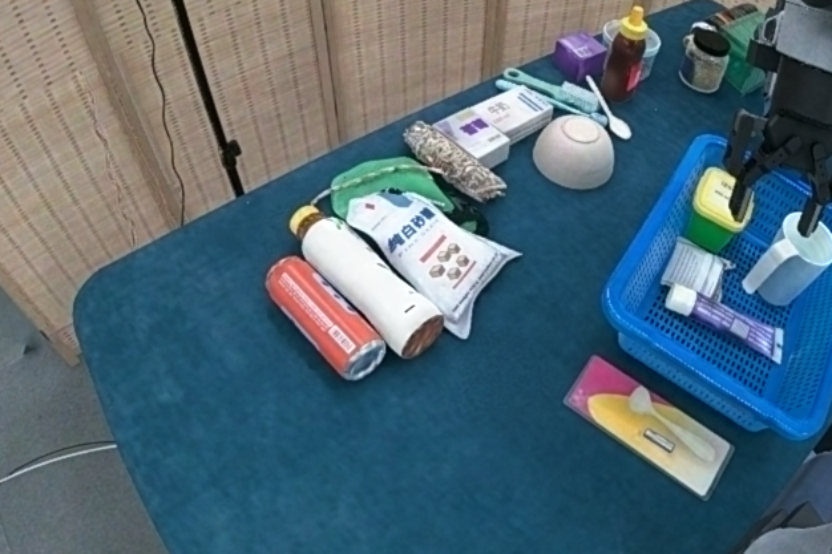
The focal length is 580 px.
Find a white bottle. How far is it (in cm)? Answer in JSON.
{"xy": [355, 273], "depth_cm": 61.5}
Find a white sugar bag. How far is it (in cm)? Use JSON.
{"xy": [429, 238], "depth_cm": 65.7}
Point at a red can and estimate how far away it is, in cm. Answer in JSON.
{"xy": [356, 346], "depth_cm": 56.6}
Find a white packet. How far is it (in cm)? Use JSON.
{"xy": [699, 267], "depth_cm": 64.2}
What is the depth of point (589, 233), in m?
0.709
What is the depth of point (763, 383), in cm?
56.9
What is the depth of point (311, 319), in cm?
59.3
